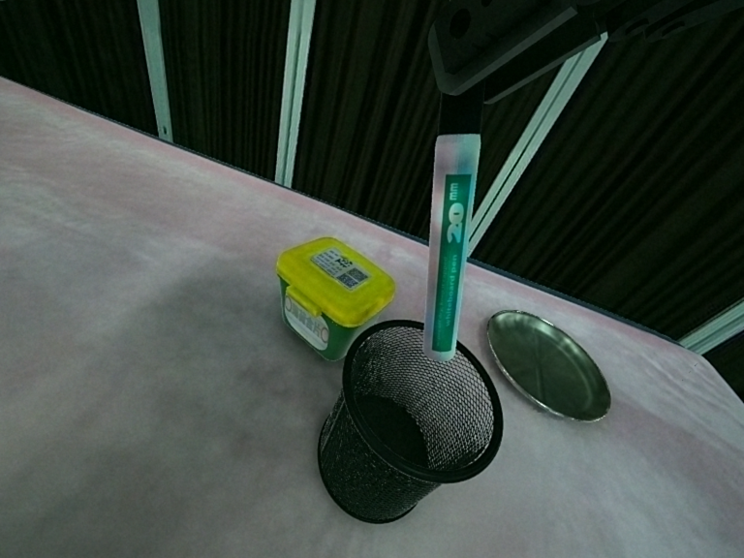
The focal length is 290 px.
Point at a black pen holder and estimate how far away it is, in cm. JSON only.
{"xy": [382, 448], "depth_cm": 12.5}
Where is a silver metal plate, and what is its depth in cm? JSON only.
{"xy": [583, 386], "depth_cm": 32.2}
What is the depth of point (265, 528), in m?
0.167
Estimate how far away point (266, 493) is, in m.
0.178
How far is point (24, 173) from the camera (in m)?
0.331
